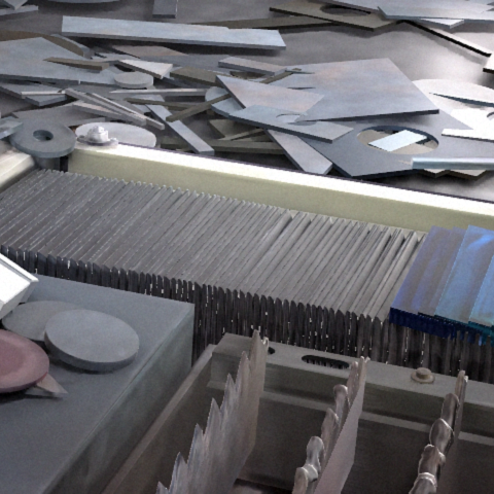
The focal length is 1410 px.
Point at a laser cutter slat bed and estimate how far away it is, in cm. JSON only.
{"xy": [237, 419], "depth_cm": 109.0}
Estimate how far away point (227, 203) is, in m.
1.412
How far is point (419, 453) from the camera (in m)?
1.131
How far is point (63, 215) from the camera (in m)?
1.360
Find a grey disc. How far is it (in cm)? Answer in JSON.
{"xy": [107, 352], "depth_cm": 109.0}
